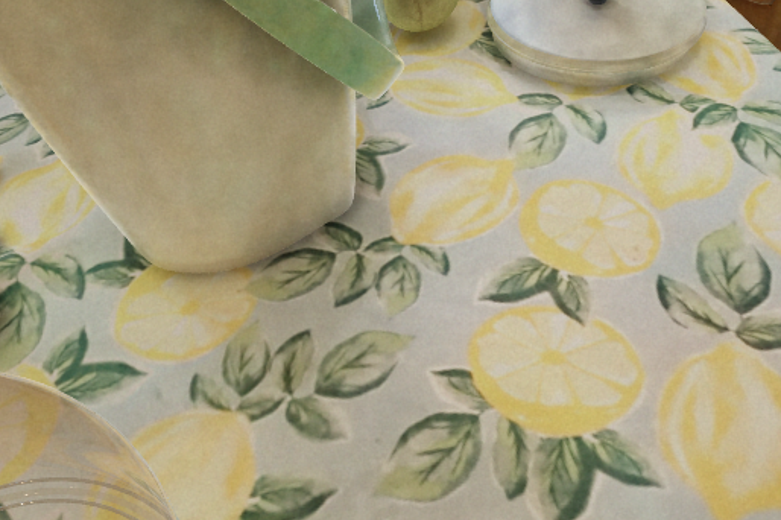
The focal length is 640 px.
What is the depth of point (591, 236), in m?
0.360
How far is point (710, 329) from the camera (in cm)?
31.7
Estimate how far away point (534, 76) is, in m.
0.454
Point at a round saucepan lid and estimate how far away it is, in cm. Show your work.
Pixel: (593, 11)
Edges: (486, 17), (706, 17)
Apparent size = 706 - 486 = 220 px
Physical size ≈ 15.0 cm
Distance from the camera = focal length × physical size / apparent size = 640 × 15.0 / 220 = 43.6 cm
